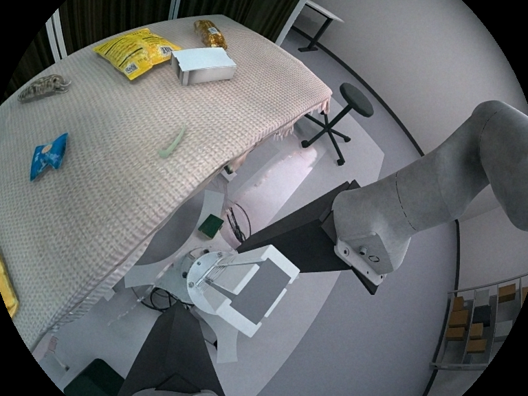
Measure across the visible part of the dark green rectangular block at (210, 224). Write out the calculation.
Actual size ≈ 9.7 cm
Opposite edges: (204, 234), (217, 216)
Size in the image = √((217 − 204)² + (234 − 216)²) = 22 px
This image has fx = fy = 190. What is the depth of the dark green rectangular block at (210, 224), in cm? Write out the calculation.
Distance from the camera = focal length × actual size / size in the image = 190 × 9.7 / 22 = 83.8 cm
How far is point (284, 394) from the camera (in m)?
0.714
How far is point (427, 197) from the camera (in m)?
0.192
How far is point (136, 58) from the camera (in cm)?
26.7
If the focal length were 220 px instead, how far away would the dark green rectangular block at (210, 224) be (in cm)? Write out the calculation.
Distance from the camera = focal length × actual size / size in the image = 220 × 9.7 / 22 = 97.0 cm
